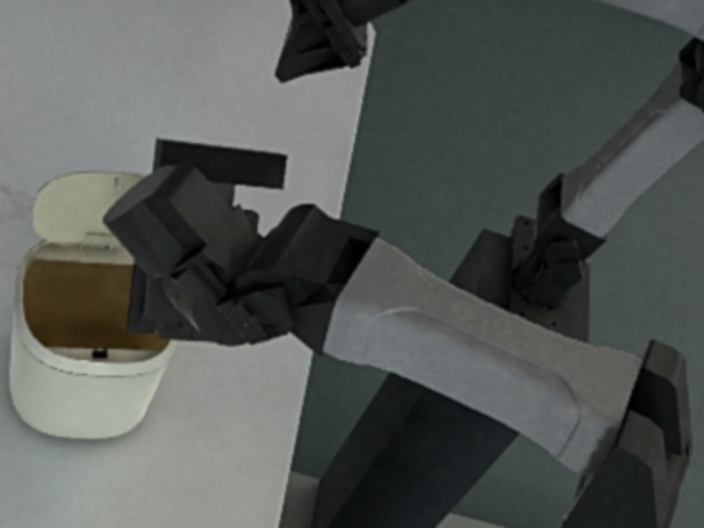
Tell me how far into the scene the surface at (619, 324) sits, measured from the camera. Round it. 2.3 m
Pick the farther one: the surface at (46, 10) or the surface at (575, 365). the surface at (46, 10)
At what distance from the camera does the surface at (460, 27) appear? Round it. 2.8 m
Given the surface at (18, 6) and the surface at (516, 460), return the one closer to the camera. the surface at (18, 6)
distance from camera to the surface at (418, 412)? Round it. 1.4 m
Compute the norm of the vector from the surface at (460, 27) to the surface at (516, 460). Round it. 1.2 m
